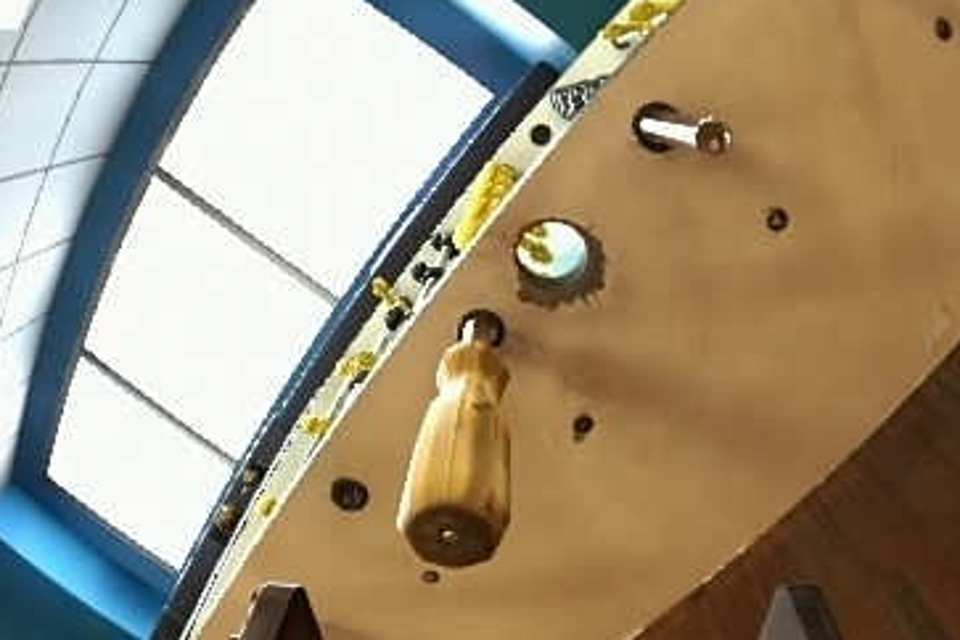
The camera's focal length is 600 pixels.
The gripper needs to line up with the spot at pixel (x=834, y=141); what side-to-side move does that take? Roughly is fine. Right by 17 cm.
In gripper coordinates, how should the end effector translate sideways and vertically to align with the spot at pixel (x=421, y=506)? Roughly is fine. Left by 4 cm and down by 3 cm.
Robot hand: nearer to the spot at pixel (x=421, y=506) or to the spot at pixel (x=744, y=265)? The spot at pixel (x=421, y=506).
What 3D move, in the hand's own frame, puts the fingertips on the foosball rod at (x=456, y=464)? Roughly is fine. Left by 3 cm, down by 3 cm and forward by 8 cm.
